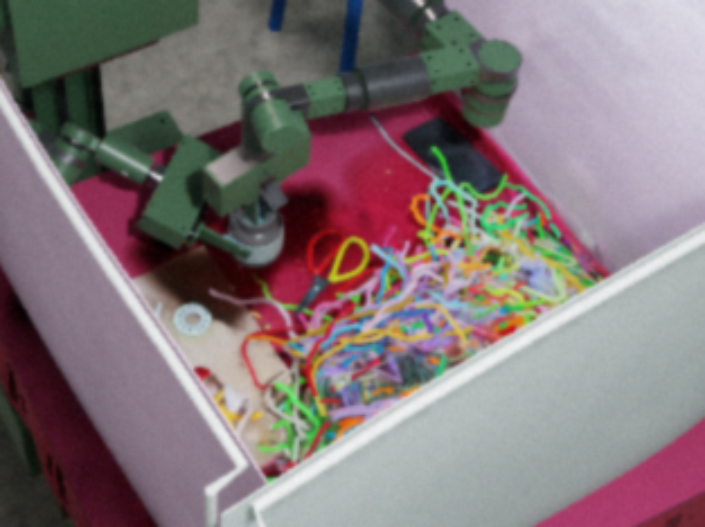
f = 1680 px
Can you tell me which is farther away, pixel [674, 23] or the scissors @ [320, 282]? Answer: The scissors @ [320, 282]
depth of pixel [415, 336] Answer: 228cm
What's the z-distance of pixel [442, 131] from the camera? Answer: 259cm
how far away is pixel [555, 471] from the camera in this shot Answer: 214cm
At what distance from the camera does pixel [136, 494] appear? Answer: 224cm
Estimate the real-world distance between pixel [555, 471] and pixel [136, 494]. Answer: 55cm
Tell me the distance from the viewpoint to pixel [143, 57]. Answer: 360cm
